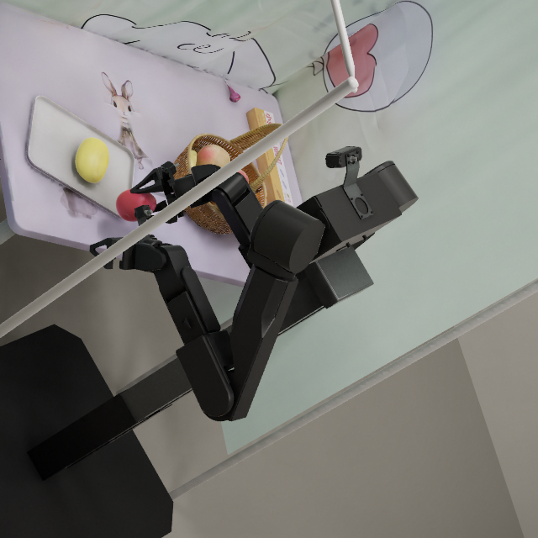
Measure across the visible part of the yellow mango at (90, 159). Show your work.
Actual size ≈ 7.6 cm
Edge pixels: (76, 154), (107, 165)
Apparent size = √((107 − 76)² + (165 − 154)²) = 33 px
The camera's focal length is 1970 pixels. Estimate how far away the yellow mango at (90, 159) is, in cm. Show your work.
Distance = focal length × actual size / apparent size = 1970 × 7.6 / 33 = 453.7 cm
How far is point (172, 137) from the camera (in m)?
4.872
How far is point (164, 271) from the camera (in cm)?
414.9
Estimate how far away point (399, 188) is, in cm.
429.5
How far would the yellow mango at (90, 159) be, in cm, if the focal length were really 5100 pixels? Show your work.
Distance = focal length × actual size / apparent size = 5100 × 7.6 / 33 = 1174.5 cm
